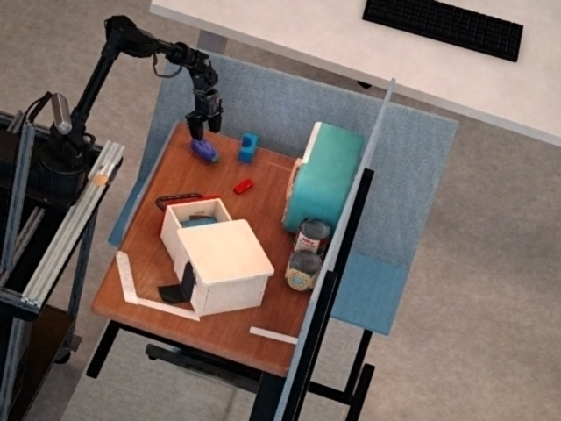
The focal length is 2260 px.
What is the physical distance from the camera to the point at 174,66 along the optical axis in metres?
4.743

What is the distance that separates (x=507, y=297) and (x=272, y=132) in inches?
41.06

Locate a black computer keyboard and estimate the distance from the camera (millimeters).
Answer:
(485, 35), 5084 millimeters

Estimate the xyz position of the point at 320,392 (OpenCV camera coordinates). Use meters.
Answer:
(0.092, 0.418, 5.194)

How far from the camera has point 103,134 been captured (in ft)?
18.705

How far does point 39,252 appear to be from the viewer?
444.6cm

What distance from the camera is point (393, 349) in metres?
5.352

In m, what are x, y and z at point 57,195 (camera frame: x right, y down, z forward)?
(-0.443, -0.030, 4.485)

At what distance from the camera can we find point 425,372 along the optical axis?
5.319 meters

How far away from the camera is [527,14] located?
17.066ft

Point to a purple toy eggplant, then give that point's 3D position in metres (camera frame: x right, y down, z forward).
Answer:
(211, 155), at (-0.142, -0.113, 4.663)

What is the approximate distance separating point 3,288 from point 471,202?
5.889 feet

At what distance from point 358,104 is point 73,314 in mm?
811

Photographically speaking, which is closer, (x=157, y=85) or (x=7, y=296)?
(x=7, y=296)

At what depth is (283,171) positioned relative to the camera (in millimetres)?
4714

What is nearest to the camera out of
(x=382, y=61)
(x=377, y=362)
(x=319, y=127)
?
(x=319, y=127)

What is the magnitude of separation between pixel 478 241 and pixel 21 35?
1.314 m

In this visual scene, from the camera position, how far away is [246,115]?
477.0cm

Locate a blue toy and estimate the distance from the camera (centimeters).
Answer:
(246, 152), 469.0 centimeters

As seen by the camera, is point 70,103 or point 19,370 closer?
point 19,370

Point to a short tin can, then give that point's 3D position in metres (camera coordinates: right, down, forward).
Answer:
(308, 266), at (0.054, 0.110, 4.446)

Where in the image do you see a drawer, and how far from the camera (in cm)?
[175,213], 445.9 cm
